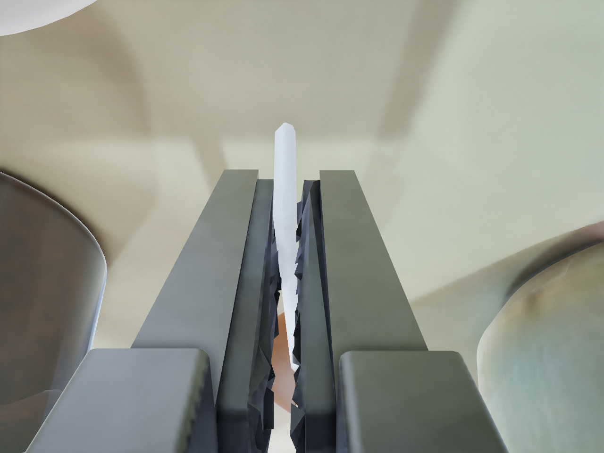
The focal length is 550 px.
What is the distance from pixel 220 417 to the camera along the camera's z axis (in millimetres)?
35

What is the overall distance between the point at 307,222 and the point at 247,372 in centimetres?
2.4

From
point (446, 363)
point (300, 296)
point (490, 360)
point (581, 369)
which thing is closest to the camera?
point (446, 363)

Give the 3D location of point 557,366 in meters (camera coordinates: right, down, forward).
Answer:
(0.065, 0.036, 0.141)

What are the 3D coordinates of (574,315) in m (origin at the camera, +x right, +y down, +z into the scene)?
(0.070, 0.023, 0.141)

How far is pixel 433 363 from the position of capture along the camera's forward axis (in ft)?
0.10

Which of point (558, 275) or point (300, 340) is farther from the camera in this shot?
point (558, 275)

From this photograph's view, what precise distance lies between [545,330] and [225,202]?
0.12 metres

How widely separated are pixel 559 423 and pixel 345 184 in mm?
106

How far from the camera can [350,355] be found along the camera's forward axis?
0.03 meters

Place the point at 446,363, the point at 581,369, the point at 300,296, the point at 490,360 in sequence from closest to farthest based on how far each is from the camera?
1. the point at 446,363
2. the point at 300,296
3. the point at 581,369
4. the point at 490,360

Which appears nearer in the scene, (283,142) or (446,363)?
(446,363)

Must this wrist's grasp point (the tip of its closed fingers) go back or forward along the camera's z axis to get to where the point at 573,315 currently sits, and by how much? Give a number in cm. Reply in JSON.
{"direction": "forward", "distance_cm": 6.9}

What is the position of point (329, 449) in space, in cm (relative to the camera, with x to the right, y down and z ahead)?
(0.2, 1.4, 3.6)

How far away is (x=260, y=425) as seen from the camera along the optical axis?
0.125 feet

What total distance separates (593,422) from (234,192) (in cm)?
11.2

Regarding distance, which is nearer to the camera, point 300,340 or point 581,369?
point 300,340

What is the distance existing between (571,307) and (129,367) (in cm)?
13.8

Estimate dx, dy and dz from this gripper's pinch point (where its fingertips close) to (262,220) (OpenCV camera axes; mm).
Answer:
(-3, -1, -14)

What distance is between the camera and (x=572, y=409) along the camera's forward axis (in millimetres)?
134

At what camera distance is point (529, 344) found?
15.0 cm

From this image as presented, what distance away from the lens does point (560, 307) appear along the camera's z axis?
0.14 meters

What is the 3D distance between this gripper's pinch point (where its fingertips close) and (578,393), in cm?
10.1

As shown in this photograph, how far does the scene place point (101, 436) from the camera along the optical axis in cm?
2.7

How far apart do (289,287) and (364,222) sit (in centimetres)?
1.6

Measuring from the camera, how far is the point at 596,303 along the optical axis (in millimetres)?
138
